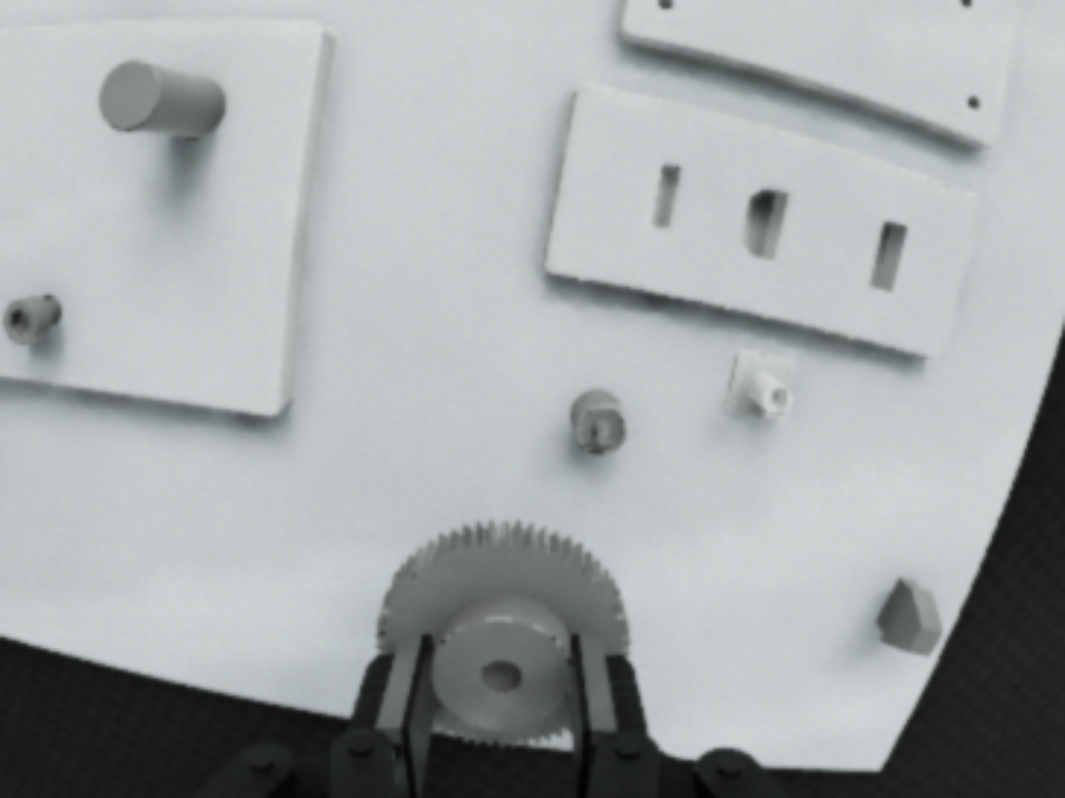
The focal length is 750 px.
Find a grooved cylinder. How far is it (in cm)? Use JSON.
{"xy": [598, 437], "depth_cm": 18.9}
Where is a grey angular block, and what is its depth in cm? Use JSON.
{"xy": [908, 600], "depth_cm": 21.9}
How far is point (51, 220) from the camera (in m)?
0.17
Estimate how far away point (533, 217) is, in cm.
18.9
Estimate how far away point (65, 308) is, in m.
0.18
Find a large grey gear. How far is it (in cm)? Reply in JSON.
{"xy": [490, 612], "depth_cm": 16.8}
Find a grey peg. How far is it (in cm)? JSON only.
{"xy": [159, 100], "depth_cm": 13.2}
